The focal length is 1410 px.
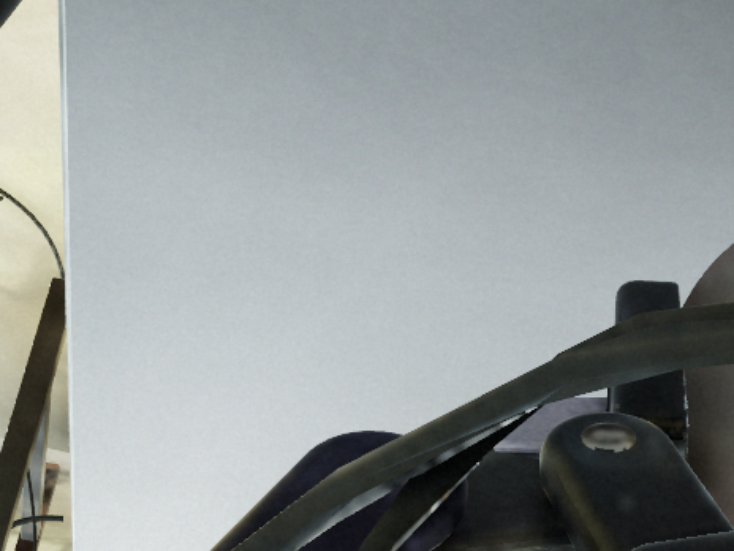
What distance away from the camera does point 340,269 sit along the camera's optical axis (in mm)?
326

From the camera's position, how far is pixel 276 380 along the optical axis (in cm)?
38.9

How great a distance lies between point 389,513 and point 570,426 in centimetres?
4.5

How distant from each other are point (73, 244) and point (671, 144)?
0.145 meters

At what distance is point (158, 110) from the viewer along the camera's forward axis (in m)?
0.279

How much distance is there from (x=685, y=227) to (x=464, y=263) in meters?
0.053

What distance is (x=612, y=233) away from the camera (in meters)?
0.293

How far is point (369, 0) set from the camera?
0.239 m

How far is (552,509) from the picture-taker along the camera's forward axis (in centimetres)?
12.1

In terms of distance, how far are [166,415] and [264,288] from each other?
0.319 feet

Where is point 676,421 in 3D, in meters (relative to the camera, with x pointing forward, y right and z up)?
(0.129, 0.029, -0.014)

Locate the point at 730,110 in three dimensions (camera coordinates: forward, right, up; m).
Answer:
(0.248, 0.065, 0.030)

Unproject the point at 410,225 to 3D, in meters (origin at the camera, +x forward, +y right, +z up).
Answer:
(0.303, 0.010, 0.011)

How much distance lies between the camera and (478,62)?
0.815 ft

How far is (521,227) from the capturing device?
0.297 metres

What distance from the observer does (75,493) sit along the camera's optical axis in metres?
0.501
